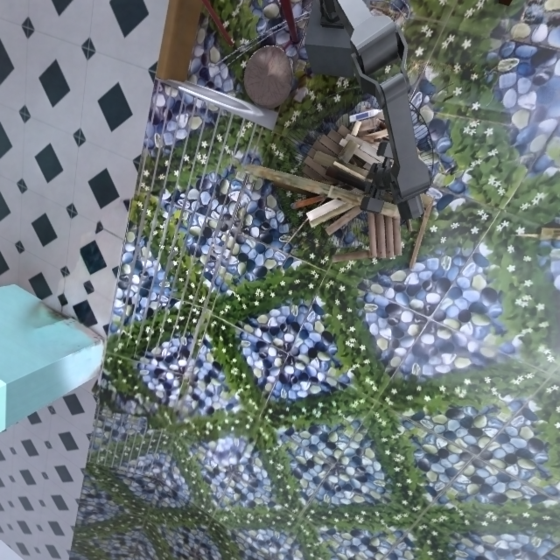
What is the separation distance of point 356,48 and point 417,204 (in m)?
0.350

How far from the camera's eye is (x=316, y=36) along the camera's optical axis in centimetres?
68.3

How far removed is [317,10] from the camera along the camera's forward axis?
0.670 metres

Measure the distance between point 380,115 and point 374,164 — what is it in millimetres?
201

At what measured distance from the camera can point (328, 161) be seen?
0.837 meters

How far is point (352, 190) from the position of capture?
2.738 ft

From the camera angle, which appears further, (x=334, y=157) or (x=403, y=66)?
(x=334, y=157)

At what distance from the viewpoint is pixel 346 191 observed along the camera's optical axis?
817 millimetres

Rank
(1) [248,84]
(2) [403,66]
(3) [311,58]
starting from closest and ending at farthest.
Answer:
(2) [403,66] < (3) [311,58] < (1) [248,84]

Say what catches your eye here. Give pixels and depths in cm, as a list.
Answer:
- pale bamboo slat [337, 204]: 85.1 cm
- green bamboo strip [297, 182]: 84.7 cm
- round wooden block [273, 73]: 84.3 cm
- brown bamboo stick [415, 253]: 85.0 cm
- brown bamboo slat panel [389, 228]: 79.9 cm

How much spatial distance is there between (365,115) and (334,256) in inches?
17.65

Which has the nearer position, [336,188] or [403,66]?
[403,66]

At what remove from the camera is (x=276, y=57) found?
2.724 ft

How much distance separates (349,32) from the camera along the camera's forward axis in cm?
50.6

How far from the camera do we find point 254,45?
86.4cm

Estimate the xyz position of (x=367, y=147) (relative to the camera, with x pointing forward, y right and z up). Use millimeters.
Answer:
(786, 275, 418)

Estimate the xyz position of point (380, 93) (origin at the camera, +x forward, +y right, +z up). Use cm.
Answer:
(44.1, 17.7, 33.1)

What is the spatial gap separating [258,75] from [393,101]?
62.8 centimetres
